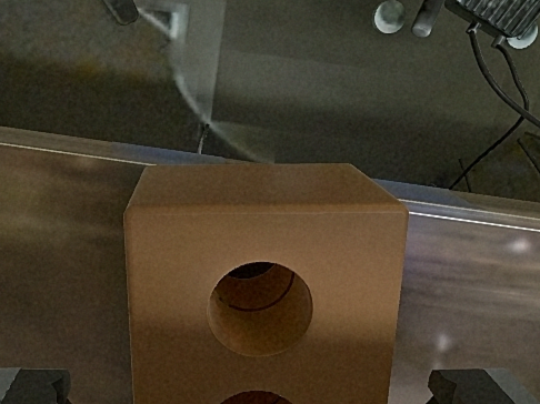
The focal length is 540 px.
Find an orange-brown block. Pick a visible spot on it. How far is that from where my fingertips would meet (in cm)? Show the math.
Where the fingertips would meet: at (248, 392), depth ~ 12.0 cm
Orange-brown block: at (288, 403), depth ~ 12.8 cm
Ahead = object depth - fingertip depth = 12.8 - 12.0 = 0.8 cm
Right of the fingertips ~ 1.0 cm
Down from the fingertips ~ 0.5 cm
Total distance = sqrt(ahead**2 + right**2 + down**2) = sqrt(0.8**2 + 1.0**2 + 0.5**2) = 1.4 cm
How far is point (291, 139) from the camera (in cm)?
100.1
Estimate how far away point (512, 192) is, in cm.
103.3
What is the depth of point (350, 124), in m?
0.993
